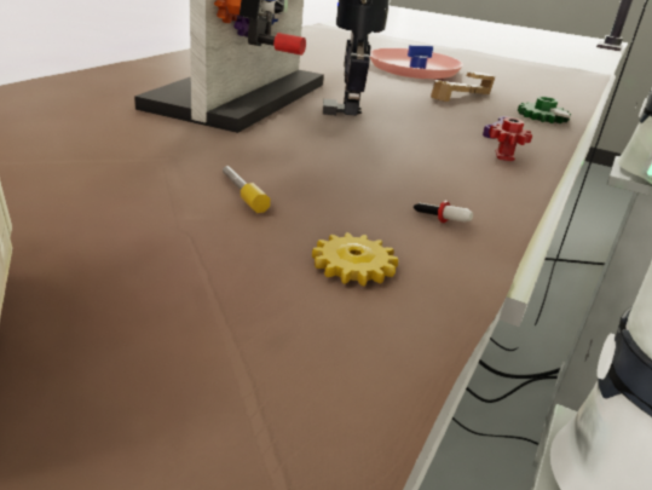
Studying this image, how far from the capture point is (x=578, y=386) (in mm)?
1314

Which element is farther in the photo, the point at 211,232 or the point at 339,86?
the point at 339,86

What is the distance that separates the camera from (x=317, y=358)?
0.404 meters

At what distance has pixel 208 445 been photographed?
33.0 cm

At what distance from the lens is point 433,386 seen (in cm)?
37.9

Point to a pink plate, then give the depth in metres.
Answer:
(397, 57), 1.303 metres

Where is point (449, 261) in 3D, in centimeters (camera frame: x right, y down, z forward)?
(11.5, 1.6, 54.1)

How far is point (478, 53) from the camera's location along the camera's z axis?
4.861 feet

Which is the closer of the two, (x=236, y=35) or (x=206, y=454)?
(x=206, y=454)

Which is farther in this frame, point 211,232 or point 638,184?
point 638,184

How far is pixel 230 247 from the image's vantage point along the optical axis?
0.525 metres

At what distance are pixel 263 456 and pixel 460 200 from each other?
0.426 meters

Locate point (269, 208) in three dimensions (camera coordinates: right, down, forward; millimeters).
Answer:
(-60, -38, 601)

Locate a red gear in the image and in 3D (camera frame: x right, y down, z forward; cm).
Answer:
[511,125], at (24.7, -16.0, 77.5)

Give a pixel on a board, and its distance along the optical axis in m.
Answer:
(275, 80), 0.977 m

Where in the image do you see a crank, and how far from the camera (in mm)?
(296, 44), 733 mm

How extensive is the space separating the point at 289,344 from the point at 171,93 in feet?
1.862

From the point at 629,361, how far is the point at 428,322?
0.455ft

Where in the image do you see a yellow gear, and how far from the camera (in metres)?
(361, 260), 0.500 metres

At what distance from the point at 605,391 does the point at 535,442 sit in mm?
1028

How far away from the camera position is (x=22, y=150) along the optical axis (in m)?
0.670

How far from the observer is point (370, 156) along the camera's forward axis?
29.99 inches

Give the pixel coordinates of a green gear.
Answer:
[544,113]
